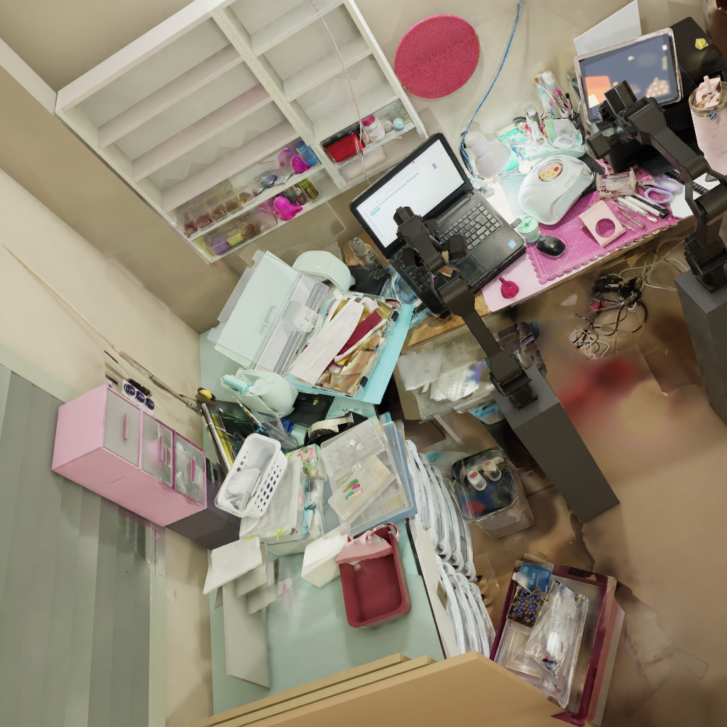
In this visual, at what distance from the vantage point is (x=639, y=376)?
270.1 cm

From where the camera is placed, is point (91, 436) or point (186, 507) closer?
point (91, 436)

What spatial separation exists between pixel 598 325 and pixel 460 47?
1208 millimetres

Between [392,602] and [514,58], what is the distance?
1.57 metres

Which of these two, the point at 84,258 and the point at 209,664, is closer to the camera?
the point at 209,664

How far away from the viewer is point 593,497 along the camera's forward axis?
7.922 feet

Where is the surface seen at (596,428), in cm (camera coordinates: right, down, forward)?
(82.1, 22.9, 267.9)

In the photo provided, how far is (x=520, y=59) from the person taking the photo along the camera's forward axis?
224.4 centimetres

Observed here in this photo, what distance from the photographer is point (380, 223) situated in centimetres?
226.2

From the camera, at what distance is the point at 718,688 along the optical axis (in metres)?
2.12

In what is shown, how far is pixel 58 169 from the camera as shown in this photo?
2159 millimetres

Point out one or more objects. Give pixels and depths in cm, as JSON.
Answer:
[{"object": "red basket", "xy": [385, 579], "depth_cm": 192.7}, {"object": "small translucent box", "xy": [375, 480], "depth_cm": 193.7}, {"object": "pink drawer tower", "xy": [141, 449], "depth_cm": 188.6}, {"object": "clear plastic box", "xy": [270, 324], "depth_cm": 235.3}, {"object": "large white paper sheet", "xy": [328, 334], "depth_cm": 232.4}]

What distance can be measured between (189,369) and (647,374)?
1605 mm

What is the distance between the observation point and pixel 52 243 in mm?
2200

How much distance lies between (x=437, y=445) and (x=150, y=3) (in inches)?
70.87

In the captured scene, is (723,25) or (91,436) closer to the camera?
(91,436)

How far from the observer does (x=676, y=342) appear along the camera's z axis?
8.858 ft

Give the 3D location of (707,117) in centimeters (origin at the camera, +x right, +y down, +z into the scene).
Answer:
(85.8, -61.3, 189.8)
